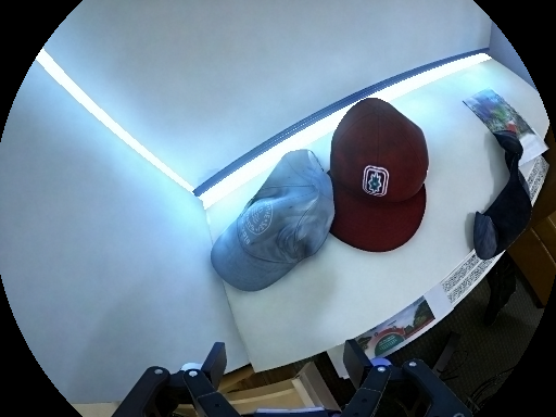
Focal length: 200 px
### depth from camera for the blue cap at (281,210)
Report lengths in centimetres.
26.7 cm

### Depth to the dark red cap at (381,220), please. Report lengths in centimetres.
26.9 cm

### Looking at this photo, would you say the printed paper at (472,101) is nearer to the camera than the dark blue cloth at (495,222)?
no

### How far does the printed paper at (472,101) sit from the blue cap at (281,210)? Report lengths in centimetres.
58.3 cm

